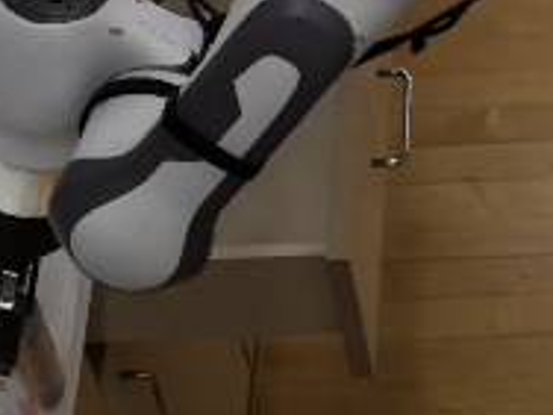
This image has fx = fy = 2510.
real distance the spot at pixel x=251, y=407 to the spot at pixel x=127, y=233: 142cm
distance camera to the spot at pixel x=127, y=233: 145cm
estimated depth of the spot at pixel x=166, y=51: 150cm
